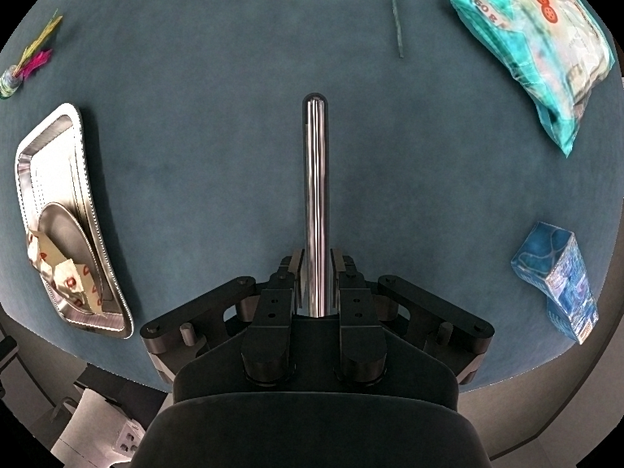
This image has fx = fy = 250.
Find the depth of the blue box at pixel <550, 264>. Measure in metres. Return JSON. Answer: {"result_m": 0.132}
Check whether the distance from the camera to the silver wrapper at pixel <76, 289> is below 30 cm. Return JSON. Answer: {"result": true}
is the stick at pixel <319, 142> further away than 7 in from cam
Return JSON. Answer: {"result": false}
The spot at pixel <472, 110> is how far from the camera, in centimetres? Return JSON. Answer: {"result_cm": 14.2}
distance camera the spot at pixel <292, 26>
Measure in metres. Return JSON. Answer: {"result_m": 0.129}
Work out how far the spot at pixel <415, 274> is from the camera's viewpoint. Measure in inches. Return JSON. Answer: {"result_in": 7.2}
